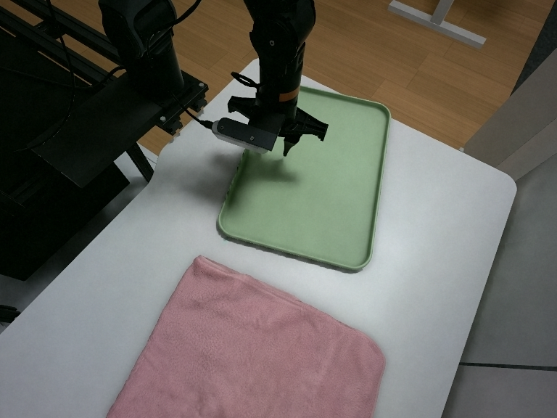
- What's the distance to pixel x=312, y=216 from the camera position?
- 53.4 centimeters
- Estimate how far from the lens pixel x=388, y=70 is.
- 179.1 centimeters
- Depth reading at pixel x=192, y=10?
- 29.4 centimeters
